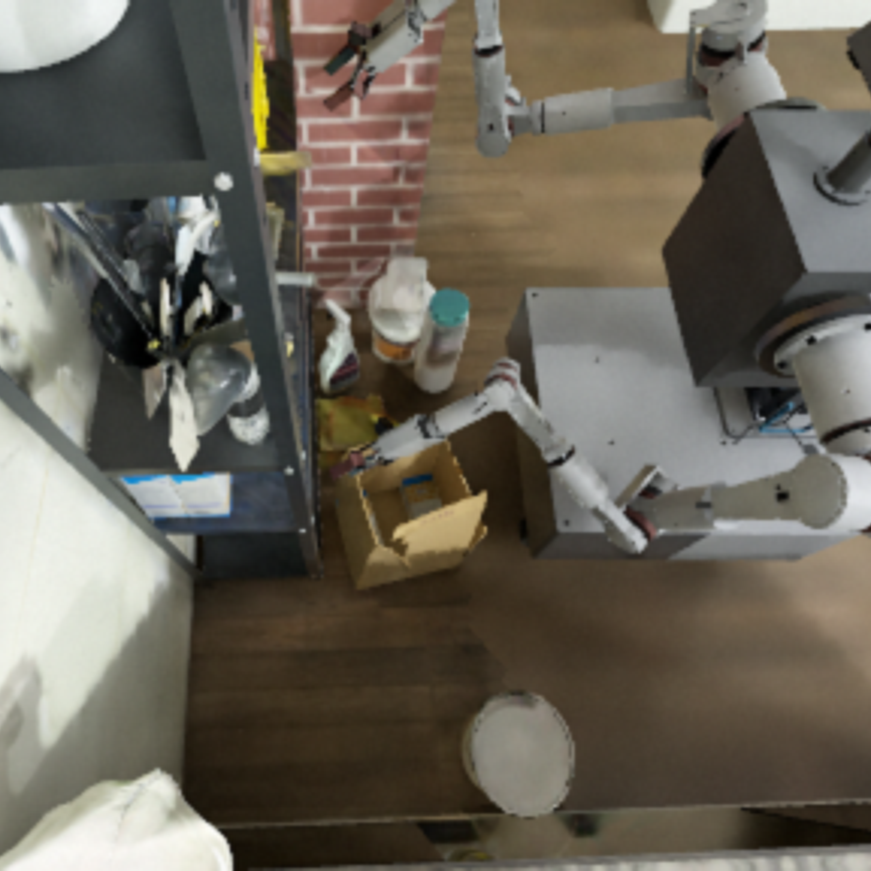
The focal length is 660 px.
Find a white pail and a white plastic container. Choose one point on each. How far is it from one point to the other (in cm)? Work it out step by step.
White pail: pixel (515, 757), depth ≈ 122.7 cm
White plastic container: pixel (400, 316), depth ≈ 163.0 cm
Difference in the image plane ≈ 91.1 cm
Depth difference = 163.0 − 122.7 = 40.3 cm
Total distance = √(difference in the image plane² + depth difference²) = √(91.1² + 40.3²) = 99.6 cm
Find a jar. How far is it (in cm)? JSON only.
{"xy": [443, 340], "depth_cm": 155.5}
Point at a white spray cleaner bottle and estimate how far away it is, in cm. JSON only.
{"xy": [343, 370], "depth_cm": 168.0}
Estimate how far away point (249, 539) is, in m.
1.54
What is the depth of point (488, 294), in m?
1.93
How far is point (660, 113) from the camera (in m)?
1.16
